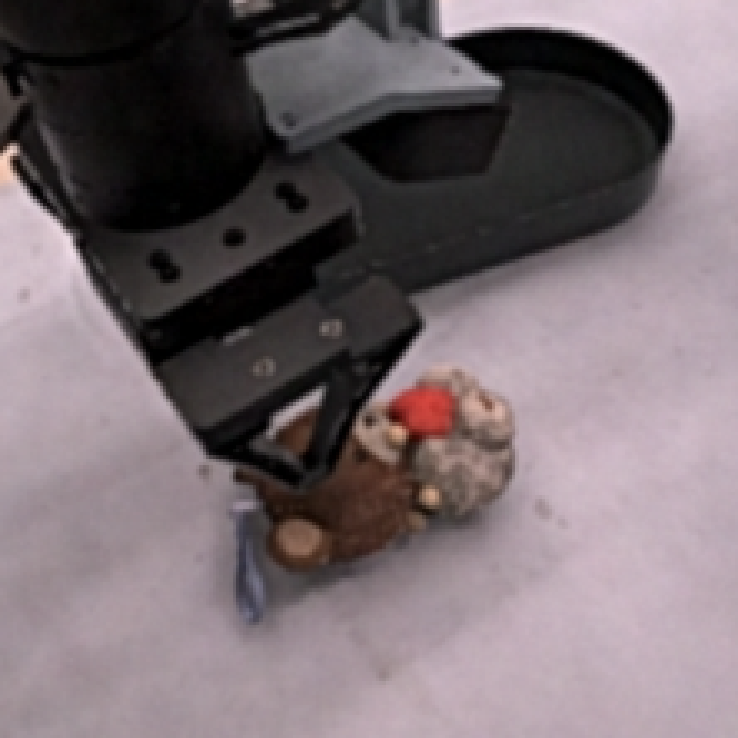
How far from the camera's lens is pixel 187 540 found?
0.443 meters

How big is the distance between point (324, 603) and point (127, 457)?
0.114 meters

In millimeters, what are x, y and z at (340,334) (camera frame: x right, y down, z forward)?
(-8, -9, 266)

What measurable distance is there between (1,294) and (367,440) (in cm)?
24.2

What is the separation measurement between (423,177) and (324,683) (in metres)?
0.204

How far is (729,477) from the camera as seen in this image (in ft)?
1.528

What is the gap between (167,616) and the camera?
42.1 cm

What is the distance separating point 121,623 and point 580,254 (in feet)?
0.959

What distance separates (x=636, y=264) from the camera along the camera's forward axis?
21.47 inches

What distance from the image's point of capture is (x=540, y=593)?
0.431 metres

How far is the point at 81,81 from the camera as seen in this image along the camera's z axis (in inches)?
8.99

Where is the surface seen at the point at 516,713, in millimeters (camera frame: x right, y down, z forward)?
(51, 124, 401)

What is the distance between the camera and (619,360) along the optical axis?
50.6cm

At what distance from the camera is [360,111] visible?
276 millimetres

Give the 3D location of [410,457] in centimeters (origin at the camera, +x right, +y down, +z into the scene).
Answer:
(1.4, 3.4, 41.7)

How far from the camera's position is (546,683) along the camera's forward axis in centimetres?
40.8
